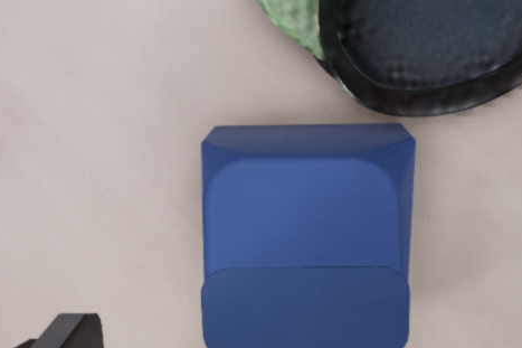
From the current fingertip position, the blue block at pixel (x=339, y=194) is reached by moving 0.6 cm right, 1.5 cm up and 6.6 cm forward.
Measured from the fingertips in the gripper frame, the spot at pixel (x=392, y=74) lies 2.4 cm right, 4.5 cm up and 11.0 cm forward.
According to the wrist camera, the spot at pixel (x=209, y=57) sits relative to the claw's center line at 5.0 cm up.
Measured left/right from the fingertips, the spot at pixel (x=209, y=57) sits 3.7 cm left.
The distance from the camera to the spot at pixel (x=209, y=57) is 24.9 cm.
